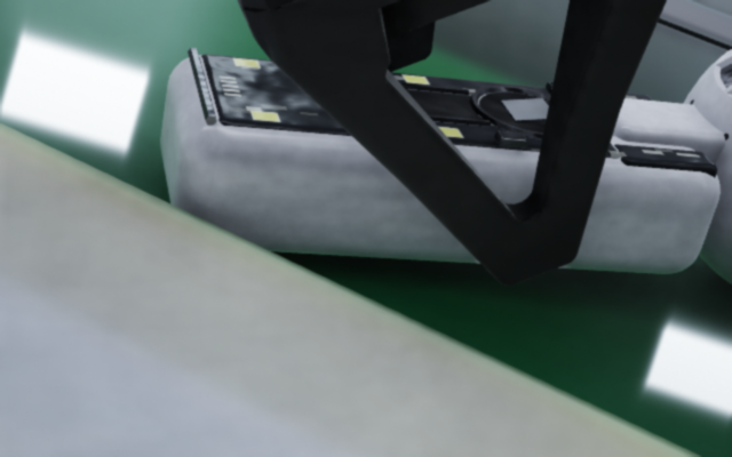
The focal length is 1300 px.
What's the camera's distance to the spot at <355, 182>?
From the viewpoint of this photo, the spot at <355, 182> is 24.7 cm away.
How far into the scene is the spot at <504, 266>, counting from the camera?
Seen from the camera, the spot at <504, 266> lies at a depth of 22.8 cm.
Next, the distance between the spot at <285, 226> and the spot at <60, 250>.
The actual distance between the spot at <285, 226> and the spot at <60, 250> is close to 4.8 cm.
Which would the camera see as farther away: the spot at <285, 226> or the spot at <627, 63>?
Comparing the spot at <285, 226> with the spot at <627, 63>, the object at greater depth is the spot at <285, 226>.
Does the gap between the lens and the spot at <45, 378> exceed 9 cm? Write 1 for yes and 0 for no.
1
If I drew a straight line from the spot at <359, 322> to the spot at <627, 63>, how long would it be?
The estimated distance from the spot at <627, 63> to the spot at <359, 322> is 6.2 cm.
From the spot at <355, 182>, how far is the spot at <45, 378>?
Straight-line distance, the spot at <355, 182> to the spot at <45, 378>: 8.2 cm.
